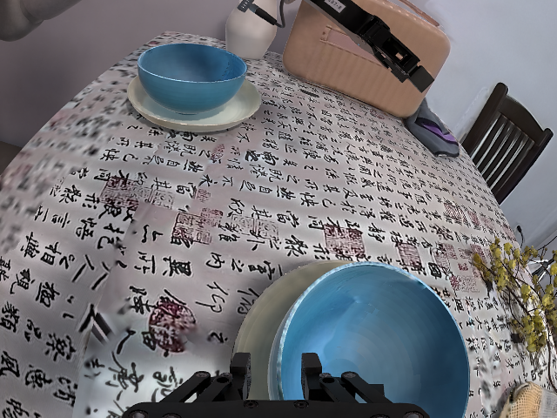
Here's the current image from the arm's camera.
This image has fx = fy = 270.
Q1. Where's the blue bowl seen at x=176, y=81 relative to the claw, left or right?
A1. Left.

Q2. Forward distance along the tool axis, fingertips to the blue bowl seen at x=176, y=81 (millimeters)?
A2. 116 mm.

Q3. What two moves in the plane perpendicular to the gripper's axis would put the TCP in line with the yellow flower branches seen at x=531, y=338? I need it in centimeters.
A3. Right: 34.5 cm / down: 8.0 cm.

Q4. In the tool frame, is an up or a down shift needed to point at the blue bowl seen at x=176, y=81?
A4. Up.

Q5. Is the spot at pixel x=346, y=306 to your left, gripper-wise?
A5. Nope.

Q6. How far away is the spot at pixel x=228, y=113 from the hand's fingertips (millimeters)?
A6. 348 mm.

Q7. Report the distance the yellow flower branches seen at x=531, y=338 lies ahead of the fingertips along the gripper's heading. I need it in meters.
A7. 0.119 m.

